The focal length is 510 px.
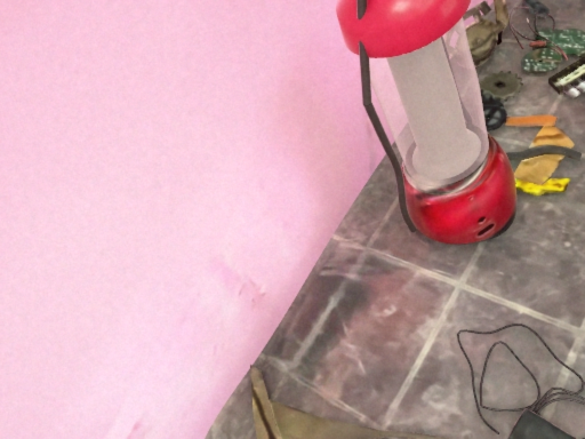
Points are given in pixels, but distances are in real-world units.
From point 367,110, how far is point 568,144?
355 mm

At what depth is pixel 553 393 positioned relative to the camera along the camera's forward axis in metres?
0.531

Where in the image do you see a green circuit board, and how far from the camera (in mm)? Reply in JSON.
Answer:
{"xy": [563, 42], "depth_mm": 784}

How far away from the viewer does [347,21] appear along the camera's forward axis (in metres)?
0.459

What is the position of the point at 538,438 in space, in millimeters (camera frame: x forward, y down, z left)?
(490, 211, -238)

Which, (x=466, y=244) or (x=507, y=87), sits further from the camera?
(x=507, y=87)

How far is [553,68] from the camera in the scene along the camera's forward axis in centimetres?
76.2

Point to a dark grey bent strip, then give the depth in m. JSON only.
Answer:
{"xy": [568, 151], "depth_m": 0.674}

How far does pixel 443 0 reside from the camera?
0.425m

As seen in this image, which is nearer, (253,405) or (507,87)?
(253,405)

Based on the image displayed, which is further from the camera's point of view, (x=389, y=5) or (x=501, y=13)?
(x=501, y=13)

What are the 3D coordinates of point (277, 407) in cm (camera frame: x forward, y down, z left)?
(63.9, 23.7, 1.9)

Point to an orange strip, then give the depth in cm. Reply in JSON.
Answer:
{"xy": [512, 120], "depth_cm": 74.2}

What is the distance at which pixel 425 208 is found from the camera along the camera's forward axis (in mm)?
634

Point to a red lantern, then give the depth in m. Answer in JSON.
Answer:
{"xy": [459, 158], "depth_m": 0.571}

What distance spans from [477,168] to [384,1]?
24.7 cm

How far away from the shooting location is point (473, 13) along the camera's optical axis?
824mm

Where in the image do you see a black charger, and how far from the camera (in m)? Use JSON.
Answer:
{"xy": [533, 422], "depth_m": 0.499}

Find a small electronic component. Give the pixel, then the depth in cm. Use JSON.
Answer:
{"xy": [573, 79], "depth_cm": 72.8}

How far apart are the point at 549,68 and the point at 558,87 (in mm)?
47

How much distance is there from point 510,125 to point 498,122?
0.016 m

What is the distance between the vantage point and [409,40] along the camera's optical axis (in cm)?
43.9

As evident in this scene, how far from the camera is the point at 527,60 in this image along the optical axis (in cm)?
79.1
